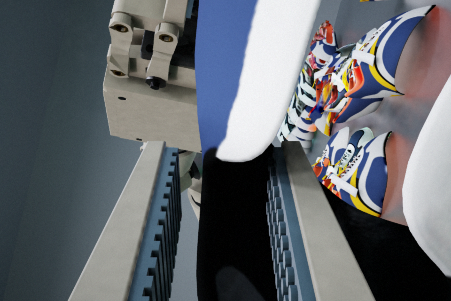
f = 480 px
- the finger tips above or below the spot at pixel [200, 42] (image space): below
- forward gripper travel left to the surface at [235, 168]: 0.04 meters
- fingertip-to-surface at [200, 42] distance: 0.04 meters
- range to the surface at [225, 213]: 0.13 meters
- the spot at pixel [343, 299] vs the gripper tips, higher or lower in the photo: lower
